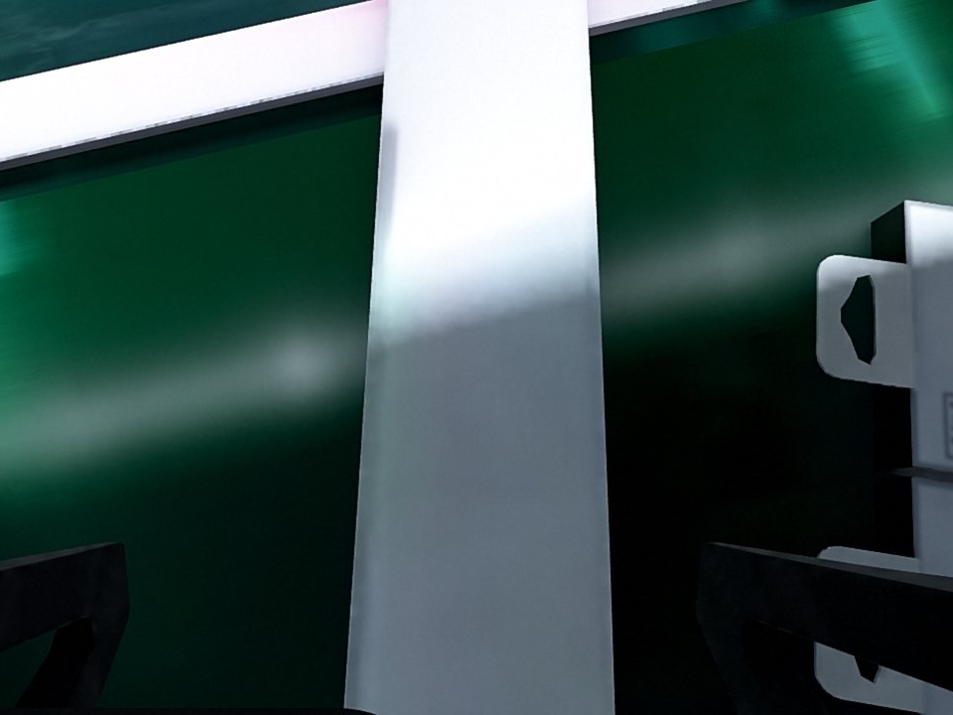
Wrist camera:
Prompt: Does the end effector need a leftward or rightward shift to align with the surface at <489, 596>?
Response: right

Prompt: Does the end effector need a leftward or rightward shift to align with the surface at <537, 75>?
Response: right

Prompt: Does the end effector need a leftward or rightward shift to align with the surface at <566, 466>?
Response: right

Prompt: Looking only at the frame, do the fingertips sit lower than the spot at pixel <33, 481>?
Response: yes

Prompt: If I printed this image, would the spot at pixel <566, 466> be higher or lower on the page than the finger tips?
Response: higher

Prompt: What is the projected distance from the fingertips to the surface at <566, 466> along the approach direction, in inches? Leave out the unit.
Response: 2.6

